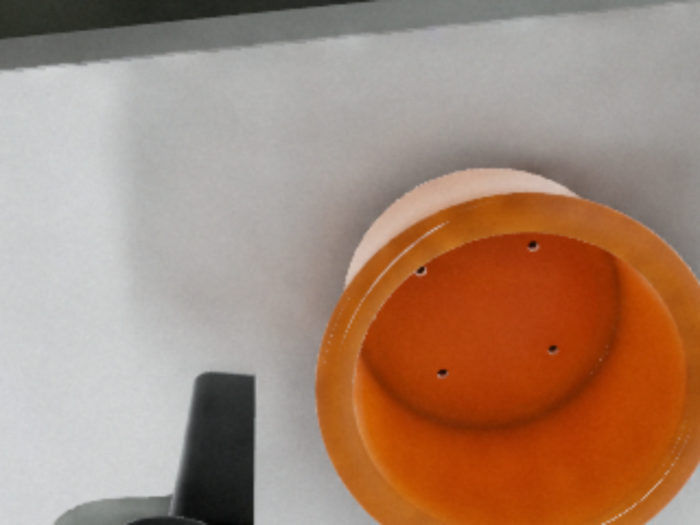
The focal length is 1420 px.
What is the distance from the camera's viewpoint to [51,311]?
211mm

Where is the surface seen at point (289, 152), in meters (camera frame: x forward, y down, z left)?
(0.205, -0.016, 0.009)

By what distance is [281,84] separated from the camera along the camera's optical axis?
20.1cm

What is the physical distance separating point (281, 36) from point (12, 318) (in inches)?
2.29

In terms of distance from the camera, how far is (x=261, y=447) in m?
0.22

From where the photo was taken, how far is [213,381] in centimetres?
15.7

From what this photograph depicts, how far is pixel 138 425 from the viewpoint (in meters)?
0.22

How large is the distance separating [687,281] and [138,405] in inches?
3.36

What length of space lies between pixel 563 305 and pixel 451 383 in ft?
0.07

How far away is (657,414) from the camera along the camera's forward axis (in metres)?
0.19

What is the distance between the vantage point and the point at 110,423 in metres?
0.22

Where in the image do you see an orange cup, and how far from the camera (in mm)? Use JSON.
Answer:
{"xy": [480, 471], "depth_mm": 205}

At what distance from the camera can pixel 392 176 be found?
0.21 m

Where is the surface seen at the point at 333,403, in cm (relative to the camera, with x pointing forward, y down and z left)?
(18.0, 1.8, 0.2)
